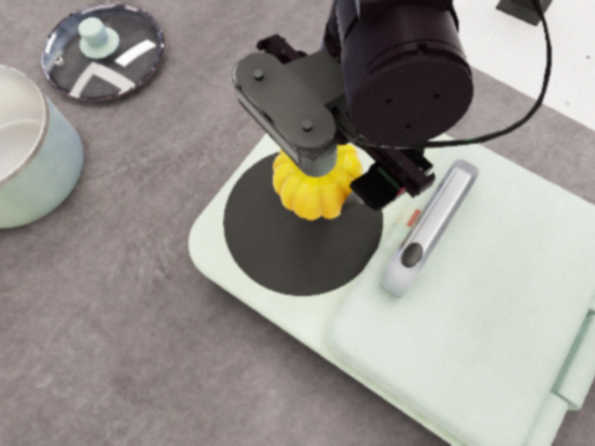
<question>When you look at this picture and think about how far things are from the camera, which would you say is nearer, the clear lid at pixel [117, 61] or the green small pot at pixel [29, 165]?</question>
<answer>green small pot</answer>
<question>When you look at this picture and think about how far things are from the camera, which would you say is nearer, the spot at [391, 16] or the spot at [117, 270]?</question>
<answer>spot at [391, 16]</answer>
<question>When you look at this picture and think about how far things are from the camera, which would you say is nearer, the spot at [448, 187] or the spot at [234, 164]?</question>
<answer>spot at [448, 187]</answer>
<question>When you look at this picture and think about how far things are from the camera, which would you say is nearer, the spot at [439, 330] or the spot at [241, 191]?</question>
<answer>spot at [439, 330]</answer>
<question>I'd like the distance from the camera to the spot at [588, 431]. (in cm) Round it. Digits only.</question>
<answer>46</answer>
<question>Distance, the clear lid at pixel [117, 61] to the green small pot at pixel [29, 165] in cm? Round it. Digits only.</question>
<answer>19</answer>
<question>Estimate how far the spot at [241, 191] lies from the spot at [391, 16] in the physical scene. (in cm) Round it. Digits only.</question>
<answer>30</answer>
